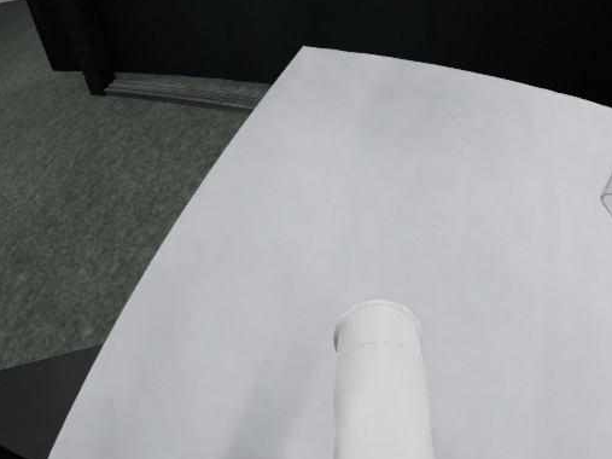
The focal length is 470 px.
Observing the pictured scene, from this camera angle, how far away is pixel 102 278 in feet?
3.470

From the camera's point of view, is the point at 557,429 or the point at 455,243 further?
the point at 455,243

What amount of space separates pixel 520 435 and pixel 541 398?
24 millimetres

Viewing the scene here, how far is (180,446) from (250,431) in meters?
0.036

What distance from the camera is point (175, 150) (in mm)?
1344

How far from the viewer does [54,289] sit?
1.047m

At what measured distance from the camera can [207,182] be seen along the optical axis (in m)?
0.325

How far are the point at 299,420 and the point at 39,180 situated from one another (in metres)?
1.415

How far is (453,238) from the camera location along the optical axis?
0.914 feet

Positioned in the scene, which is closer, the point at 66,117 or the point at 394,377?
the point at 394,377

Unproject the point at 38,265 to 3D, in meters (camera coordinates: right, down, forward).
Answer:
(-0.707, 0.081, 1.101)

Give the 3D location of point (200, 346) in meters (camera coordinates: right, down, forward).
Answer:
(-0.057, 0.062, 0.243)

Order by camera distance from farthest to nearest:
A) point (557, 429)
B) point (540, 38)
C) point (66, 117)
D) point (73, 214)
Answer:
point (66, 117)
point (73, 214)
point (540, 38)
point (557, 429)

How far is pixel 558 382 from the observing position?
21.2cm

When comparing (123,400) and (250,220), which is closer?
(123,400)

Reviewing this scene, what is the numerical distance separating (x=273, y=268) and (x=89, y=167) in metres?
1.260

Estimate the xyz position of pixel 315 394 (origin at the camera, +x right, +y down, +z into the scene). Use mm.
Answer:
(4, 81, 221)

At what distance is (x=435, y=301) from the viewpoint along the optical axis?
251mm

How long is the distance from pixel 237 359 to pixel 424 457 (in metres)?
0.173

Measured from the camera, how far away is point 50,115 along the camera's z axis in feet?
5.145

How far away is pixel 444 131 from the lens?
1.141ft

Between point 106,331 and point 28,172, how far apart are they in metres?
0.742

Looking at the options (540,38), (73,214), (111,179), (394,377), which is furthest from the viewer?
(111,179)
